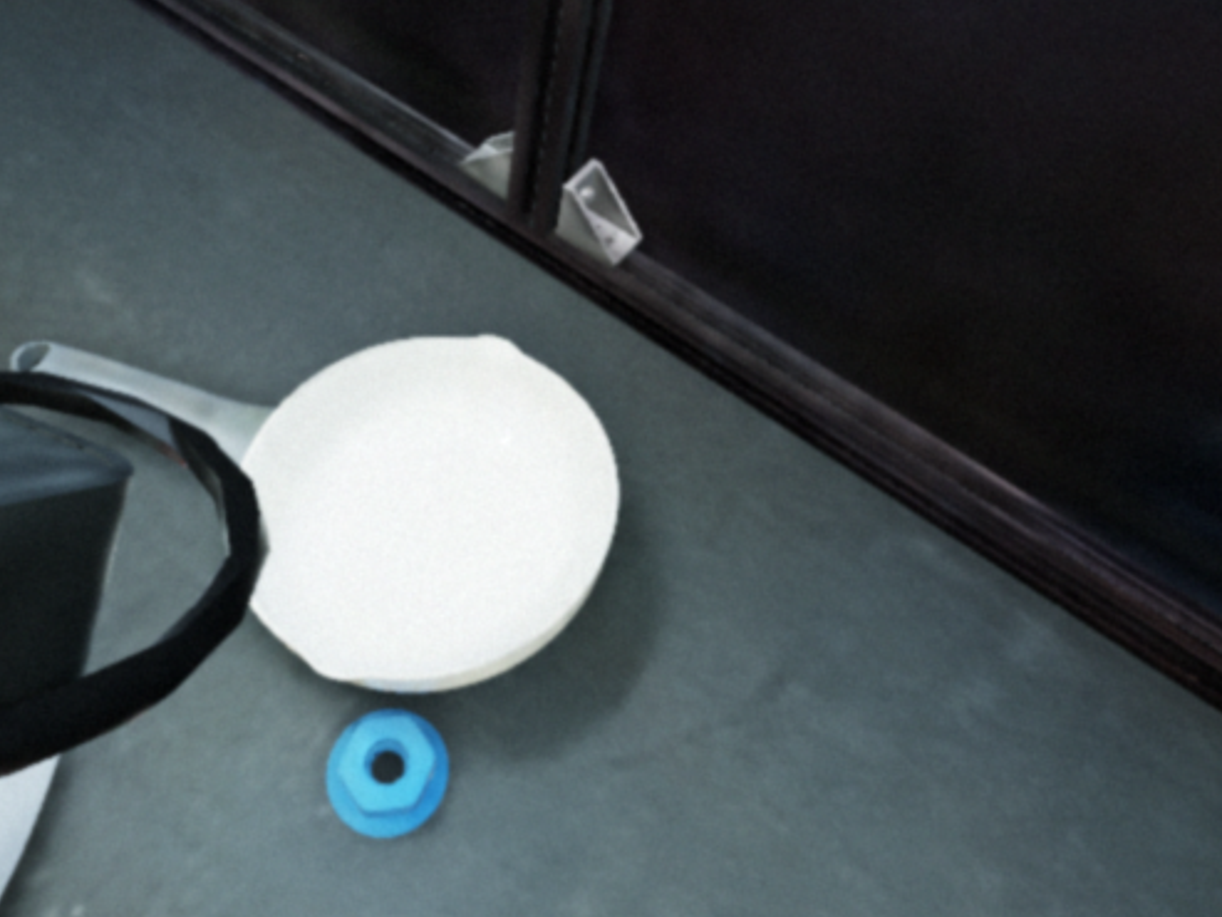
will need to grip the blue flanged ring, how wide is it
Answer in a sentence. I'd say 34 millimetres.
Along the viewing direction, how far away is the blue flanged ring? Tell me briefly. Looks like 281 millimetres.
